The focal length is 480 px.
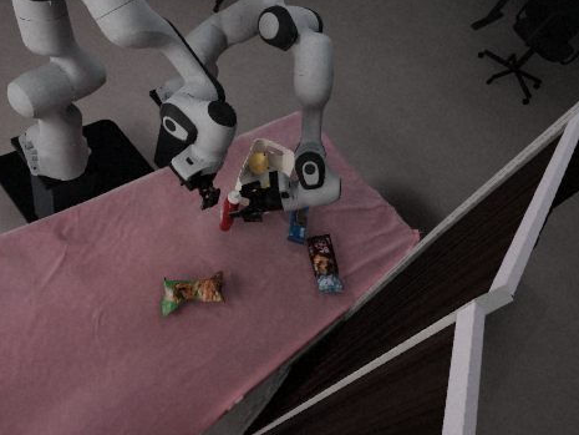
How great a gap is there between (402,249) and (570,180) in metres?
0.600

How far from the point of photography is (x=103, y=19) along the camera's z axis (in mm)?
939

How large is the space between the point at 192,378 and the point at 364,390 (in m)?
0.747

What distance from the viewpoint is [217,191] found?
1213 millimetres

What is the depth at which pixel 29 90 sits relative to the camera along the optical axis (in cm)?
111.2

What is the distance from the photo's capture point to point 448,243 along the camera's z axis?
1055 millimetres

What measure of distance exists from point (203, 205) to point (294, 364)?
979mm

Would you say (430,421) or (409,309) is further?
(409,309)

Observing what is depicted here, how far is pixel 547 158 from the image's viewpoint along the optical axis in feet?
2.775

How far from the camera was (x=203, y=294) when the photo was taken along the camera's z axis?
4.585 feet

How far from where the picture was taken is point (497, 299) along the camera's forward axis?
0.504m

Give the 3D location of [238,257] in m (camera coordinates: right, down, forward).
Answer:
(-0.163, 0.126, 1.528)

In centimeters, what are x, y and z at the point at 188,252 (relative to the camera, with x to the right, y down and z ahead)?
(-31.1, 10.6, 147.8)

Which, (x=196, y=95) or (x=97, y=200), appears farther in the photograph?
(x=97, y=200)

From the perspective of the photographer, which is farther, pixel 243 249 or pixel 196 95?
pixel 243 249

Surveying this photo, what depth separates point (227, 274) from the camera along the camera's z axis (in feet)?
4.863

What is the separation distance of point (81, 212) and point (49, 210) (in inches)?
8.43
